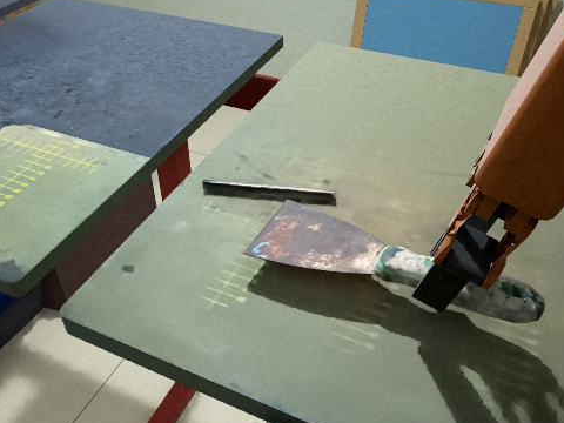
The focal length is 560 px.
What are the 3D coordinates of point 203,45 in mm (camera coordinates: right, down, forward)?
(-104, -222, 743)

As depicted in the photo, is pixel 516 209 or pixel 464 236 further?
pixel 464 236

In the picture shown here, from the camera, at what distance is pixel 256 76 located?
2.657 feet

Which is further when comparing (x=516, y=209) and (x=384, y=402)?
(x=384, y=402)

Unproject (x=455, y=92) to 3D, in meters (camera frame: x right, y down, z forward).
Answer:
(0.196, -0.135, 0.644)

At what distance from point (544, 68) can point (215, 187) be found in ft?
1.058

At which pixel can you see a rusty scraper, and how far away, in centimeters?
(296,226), 43.1 centimeters

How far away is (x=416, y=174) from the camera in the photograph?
52.4 cm

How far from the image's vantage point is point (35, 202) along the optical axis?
1.609ft

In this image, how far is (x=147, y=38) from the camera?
761 mm

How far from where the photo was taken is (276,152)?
55.1 centimetres

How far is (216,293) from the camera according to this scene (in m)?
0.411

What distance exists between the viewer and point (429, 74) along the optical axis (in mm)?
677

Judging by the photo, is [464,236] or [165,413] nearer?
[464,236]

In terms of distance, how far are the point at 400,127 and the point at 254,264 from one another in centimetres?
24.6

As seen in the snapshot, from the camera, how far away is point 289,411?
34.0 cm

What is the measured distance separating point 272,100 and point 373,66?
0.490ft

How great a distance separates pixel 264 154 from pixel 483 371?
282 mm

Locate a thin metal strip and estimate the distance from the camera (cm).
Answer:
[227, 186], 49.6 cm
